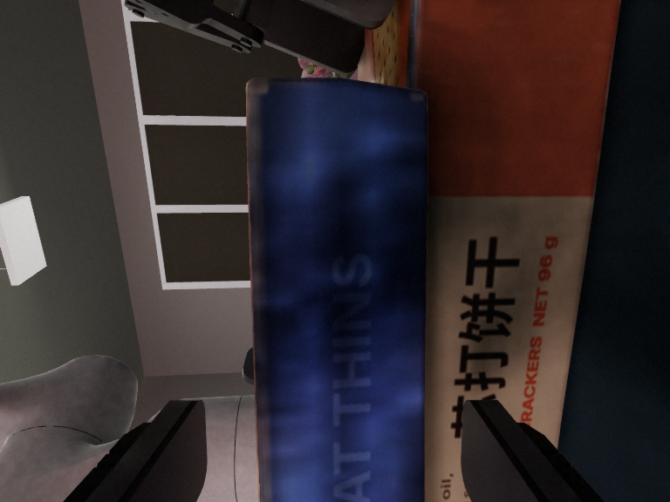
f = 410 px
Q: What's the as-the-crow-flies distance from point (434, 145) to point (299, 179) (cm)? No need to be exact.
A: 4 centimeters.
Q: What is the depth value of point (583, 64) (cm)? No need to be exact.
A: 10 centimeters.
Q: How far into the scene is point (434, 145), counting from the camera (cm)? No need to be exact.
A: 10 centimeters.
Q: How far is it from point (324, 115) over to point (516, 95) (cm)? No need to be exact.
A: 5 centimeters.
Q: How far apart are point (583, 64) and point (270, 500) in real space, point to point (cm)? No need to be exact.
A: 13 centimeters.
Q: Camera-to-point (184, 445) range (cm)? No need to be exact.
A: 8 centimeters.
